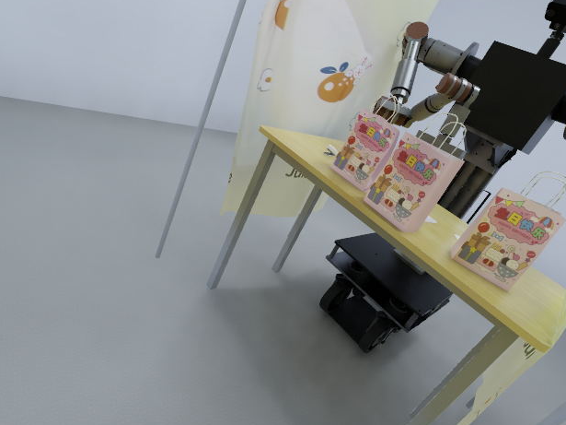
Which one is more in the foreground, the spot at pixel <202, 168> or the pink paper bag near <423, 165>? The pink paper bag near <423, 165> is closest.
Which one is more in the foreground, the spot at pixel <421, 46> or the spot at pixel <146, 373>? The spot at pixel <146, 373> is closest.
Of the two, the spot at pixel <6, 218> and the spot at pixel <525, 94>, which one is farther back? Probably the spot at pixel <6, 218>.
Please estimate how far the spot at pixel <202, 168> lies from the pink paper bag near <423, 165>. About 1.96 m.
